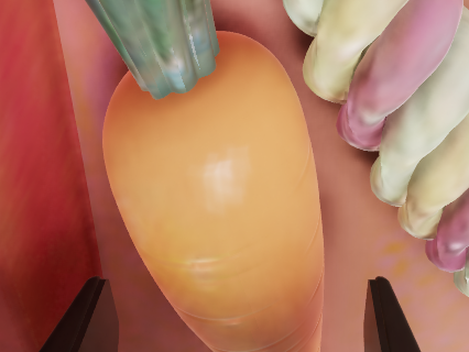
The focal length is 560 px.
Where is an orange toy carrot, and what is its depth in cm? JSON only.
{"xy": [244, 169], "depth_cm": 6.2}
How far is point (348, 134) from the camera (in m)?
0.07
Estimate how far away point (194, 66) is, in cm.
6.1
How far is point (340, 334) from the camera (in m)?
0.13
